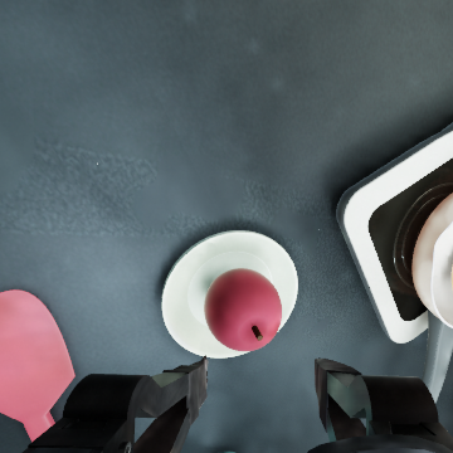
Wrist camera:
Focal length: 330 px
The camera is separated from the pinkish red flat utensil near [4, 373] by 201 mm.
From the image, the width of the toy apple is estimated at 48 mm.
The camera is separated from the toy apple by 189 mm.
